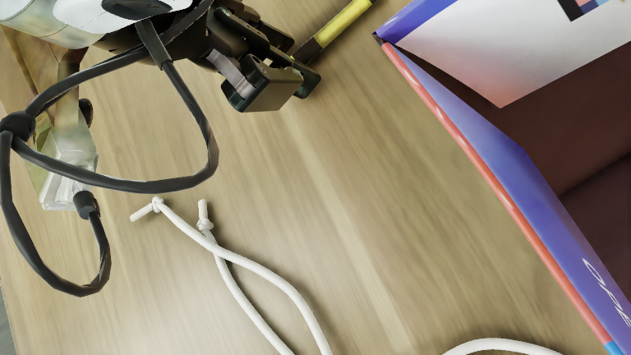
Tell me the distance between the camera and the thin white rope at pixel <210, 243>. Measure in inches. Digits only.

21.5

Estimate the real-world distance between the small yellow screwdriver at pixel <315, 43> and the spot at <88, 124>. Measure in inches. Digits only.

7.1

Estimate the extra distance from the camera to the spot at <411, 234> compared with the spot at <16, 131>. Measure in inches. Digits only.

6.3

Could you work out the distance between the spot at <543, 57> and the thin white rope at pixel <210, 243>? Measure in inches. Digits only.

12.1

how much deeper in the frame is the small yellow screwdriver at pixel <315, 43> than the spot at <88, 124>
Measure in inches. Digits only.

4.4

please estimate depth for the spot at <543, 57>
Measure in inches. Digits only.

11.8

Who is nearer to the camera, the spot at <403, 329> or the spot at <263, 165>?

spot at <403, 329>

